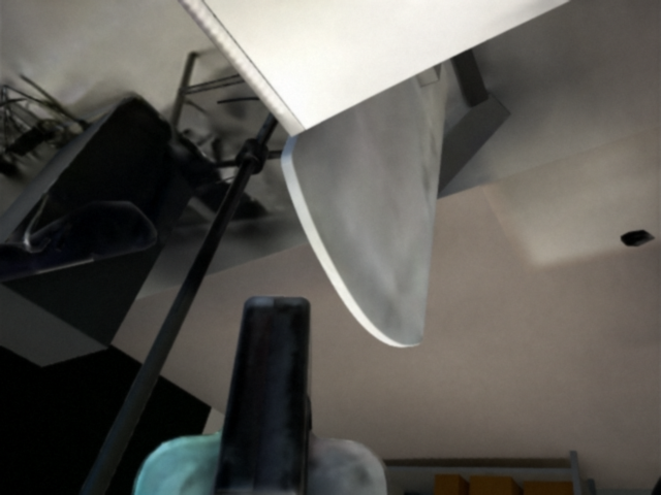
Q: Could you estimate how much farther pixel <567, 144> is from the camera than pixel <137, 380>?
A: Depth difference is 55.1 centimeters.
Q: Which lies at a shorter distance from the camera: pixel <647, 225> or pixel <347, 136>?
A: Pixel <347, 136> sits closer.
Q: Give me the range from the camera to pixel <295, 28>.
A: 27.1 centimeters from the camera.
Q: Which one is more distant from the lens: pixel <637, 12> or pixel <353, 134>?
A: Pixel <637, 12> is deeper.
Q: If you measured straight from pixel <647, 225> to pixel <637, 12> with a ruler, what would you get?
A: Close to 61.1 centimeters.
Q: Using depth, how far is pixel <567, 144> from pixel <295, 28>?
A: The distance is about 112.0 centimeters.
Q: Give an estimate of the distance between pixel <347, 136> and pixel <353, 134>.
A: ~1.4 centimeters
